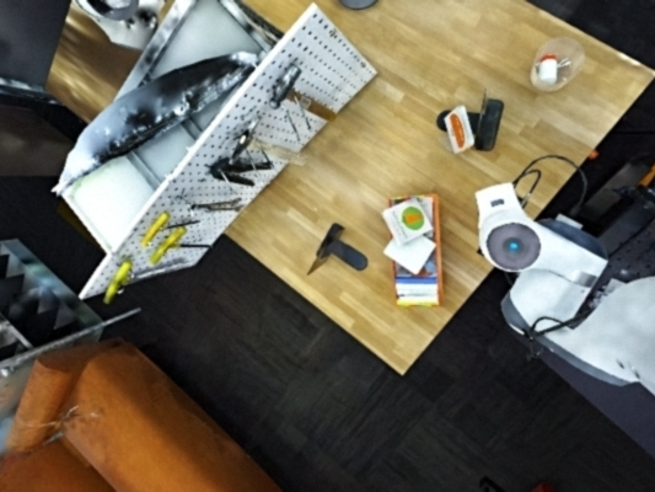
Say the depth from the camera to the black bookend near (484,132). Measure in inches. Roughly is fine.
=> around 37 inches
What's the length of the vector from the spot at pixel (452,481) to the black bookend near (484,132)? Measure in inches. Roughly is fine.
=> around 67 inches
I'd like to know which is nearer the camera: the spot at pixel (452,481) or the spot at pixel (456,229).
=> the spot at pixel (456,229)
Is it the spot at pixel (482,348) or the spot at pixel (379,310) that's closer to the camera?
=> the spot at pixel (379,310)
